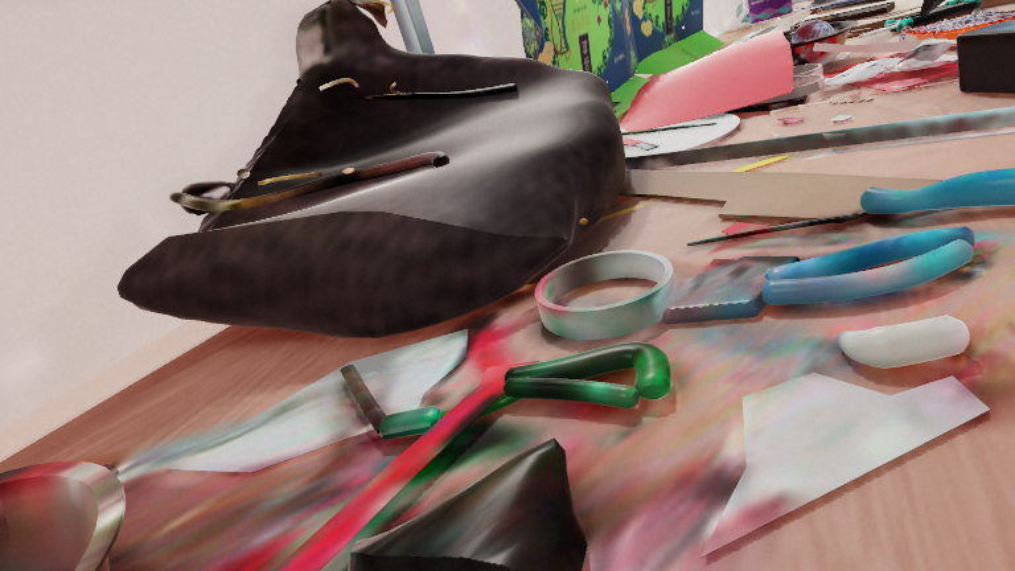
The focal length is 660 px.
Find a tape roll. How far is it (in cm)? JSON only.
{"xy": [578, 270], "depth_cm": 39.9}
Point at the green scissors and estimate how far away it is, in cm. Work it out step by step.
Pixel: (561, 382)
Edges: (503, 383), (671, 372)
Apparent span = √((671 − 503)² + (383 − 372)²) = 168 px
Real span ≈ 7.4 cm
Distance from the camera = focal length × real span / apparent span = 660 × 7.4 / 168 = 29.1 cm
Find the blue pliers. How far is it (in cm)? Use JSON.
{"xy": [816, 279], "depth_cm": 30.5}
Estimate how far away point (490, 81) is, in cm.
60.9
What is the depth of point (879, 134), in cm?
51.5
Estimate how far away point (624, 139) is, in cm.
73.6
